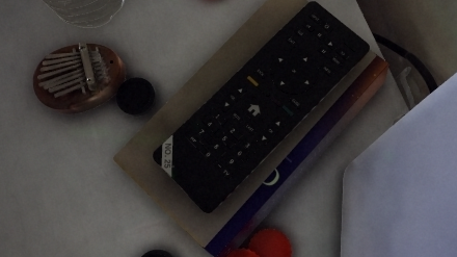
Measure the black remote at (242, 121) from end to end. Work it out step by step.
Actual size ≈ 15.8 cm
Endpoints: (179, 186), (342, 22)
Apparent size = √((342 − 179)² + (186 − 22)²) = 231 px
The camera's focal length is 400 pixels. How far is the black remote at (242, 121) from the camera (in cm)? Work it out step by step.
Depth = focal length × actual size ÷ apparent size = 400 × 15.8 ÷ 231 = 27.4 cm
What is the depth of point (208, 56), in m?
0.335
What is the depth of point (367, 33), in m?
0.334
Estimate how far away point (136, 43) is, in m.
0.340
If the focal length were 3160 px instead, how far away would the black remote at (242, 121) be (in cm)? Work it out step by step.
Depth = focal length × actual size ÷ apparent size = 3160 × 15.8 ÷ 231 = 216.1 cm
